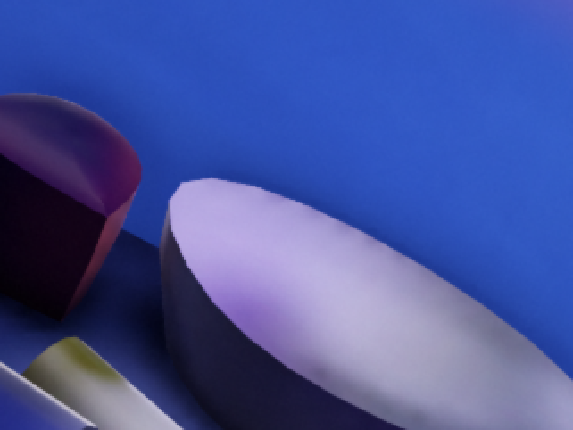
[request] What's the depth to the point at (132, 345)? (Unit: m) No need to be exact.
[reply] 1.02 meters
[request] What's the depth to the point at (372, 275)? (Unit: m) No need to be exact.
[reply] 1.00 meters
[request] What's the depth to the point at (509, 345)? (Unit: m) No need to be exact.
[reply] 1.00 meters
